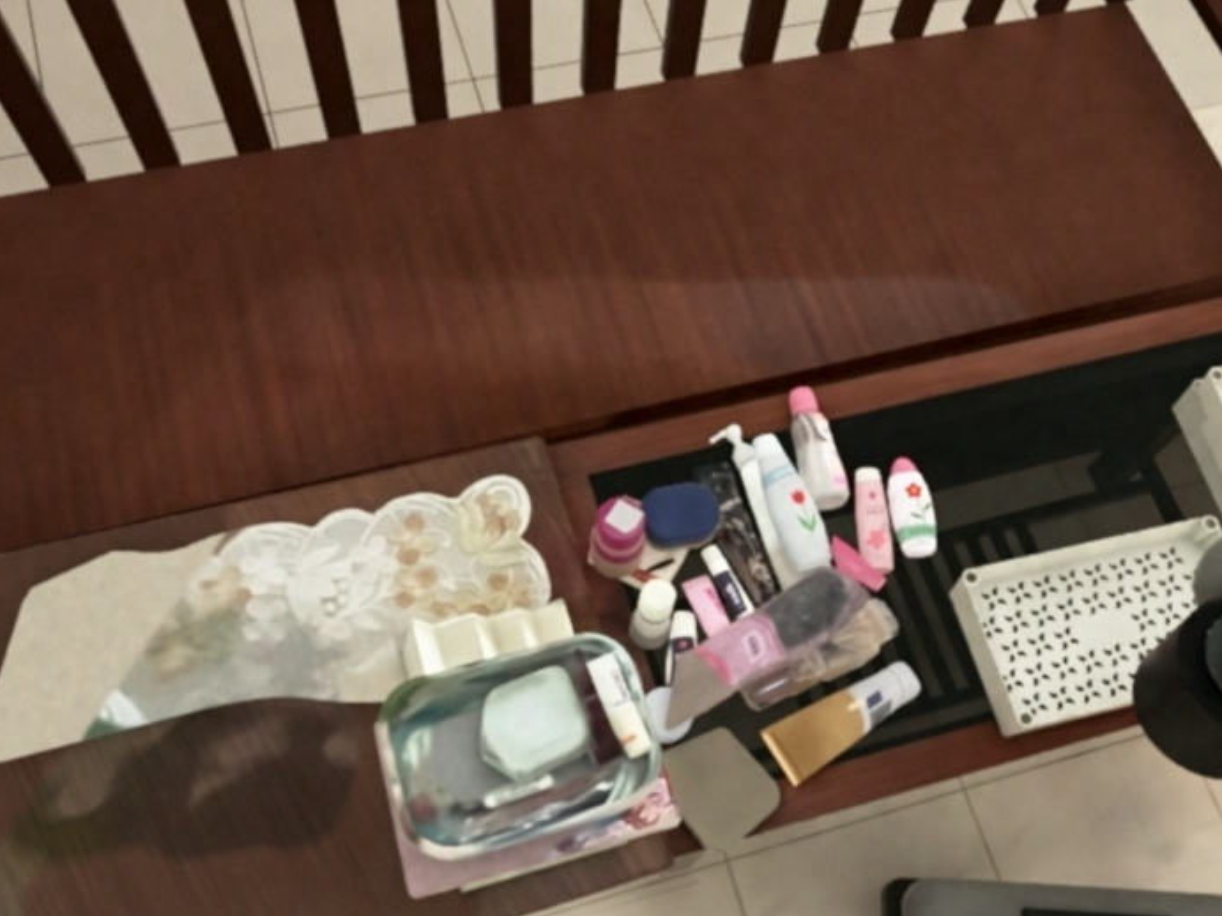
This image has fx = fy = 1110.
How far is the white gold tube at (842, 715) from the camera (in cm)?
122.9
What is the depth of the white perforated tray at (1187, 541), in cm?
127.0
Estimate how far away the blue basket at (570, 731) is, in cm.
92.6
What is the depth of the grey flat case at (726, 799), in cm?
117.0
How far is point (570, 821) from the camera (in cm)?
90.8
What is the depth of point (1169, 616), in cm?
130.2
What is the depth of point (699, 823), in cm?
117.6
